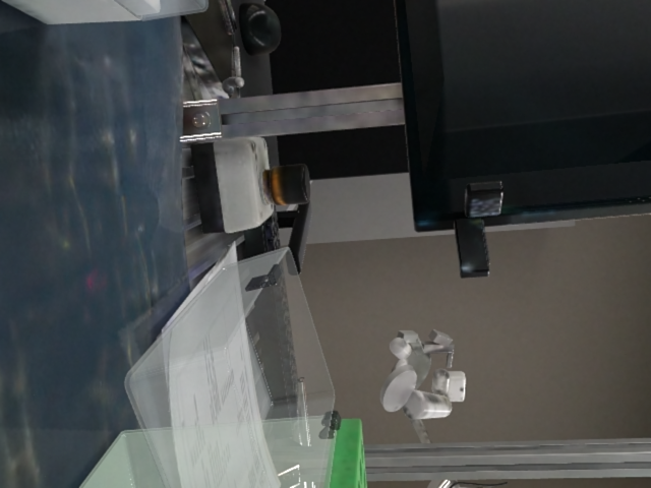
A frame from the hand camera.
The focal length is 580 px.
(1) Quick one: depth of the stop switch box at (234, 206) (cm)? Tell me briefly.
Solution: About 48.9 cm.
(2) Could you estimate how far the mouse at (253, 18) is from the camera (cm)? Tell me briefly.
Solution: Looks like 66.3 cm.
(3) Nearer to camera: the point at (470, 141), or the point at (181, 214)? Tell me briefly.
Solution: That's the point at (470, 141).
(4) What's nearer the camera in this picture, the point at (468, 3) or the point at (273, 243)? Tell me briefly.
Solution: The point at (468, 3) is closer.
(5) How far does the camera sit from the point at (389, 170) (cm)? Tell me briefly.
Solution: That's 155.3 cm.
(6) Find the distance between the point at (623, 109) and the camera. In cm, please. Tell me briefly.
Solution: I'd say 35.1 cm.
